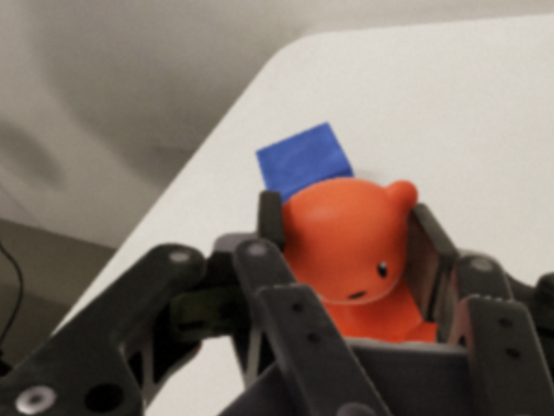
which of the spot at (269,109) and the spot at (418,103) does the camera see from farther away
Answer in a sentence. -> The spot at (269,109) is the more distant one.
What is the distance between the spot at (519,23) and the spot at (388,198), measured point to point? Tell me briefly. -> Somewhere around 368 mm.
In this photo, does the spot at (519,23) lie less than 300 mm from the point the shot was taken from? (Y/N) -> N
camera to the spot at (206,370) distance pls
Answer in a sentence. -> It's 303 mm away.
Tell me which of the spot at (502,411) and the spot at (388,198) is more distant from the lens. Answer in a sentence. -> That's the spot at (388,198).
please estimate depth for the spot at (247,247)
Tell me briefly. -> 124 mm or so.
Tell me how far it is between the spot at (247,247) and the spot at (502,411). Tell me briefly. -> About 65 mm, straight-line.
How far off is the spot at (418,103) from the spot at (269,109)? Tell me briefly. -> Roughly 141 mm in a straight line.
